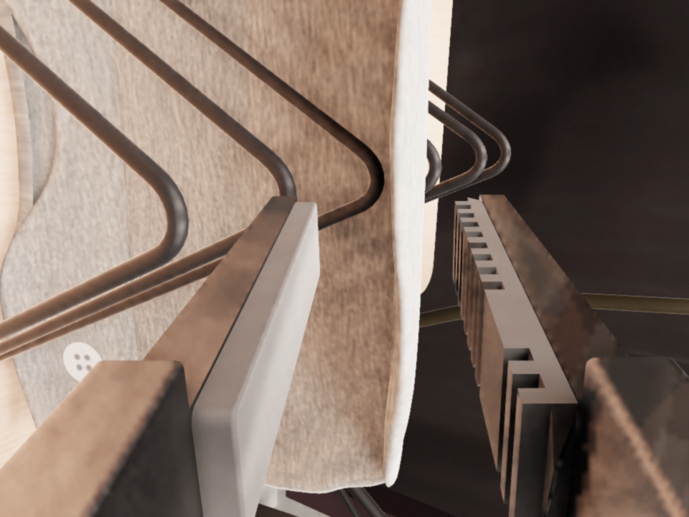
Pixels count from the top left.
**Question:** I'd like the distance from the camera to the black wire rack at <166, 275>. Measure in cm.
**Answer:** approx. 15.4 cm

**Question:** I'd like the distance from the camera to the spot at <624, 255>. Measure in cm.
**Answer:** approx. 146.3 cm

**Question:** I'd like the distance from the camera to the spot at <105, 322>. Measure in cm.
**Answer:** approx. 26.4 cm

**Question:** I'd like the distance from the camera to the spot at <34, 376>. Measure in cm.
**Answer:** approx. 28.2 cm

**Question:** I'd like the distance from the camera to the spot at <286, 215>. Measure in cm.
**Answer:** approx. 8.9 cm

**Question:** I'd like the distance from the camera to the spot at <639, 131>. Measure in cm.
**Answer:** approx. 138.4 cm

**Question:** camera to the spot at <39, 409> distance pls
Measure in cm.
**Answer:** approx. 28.6 cm

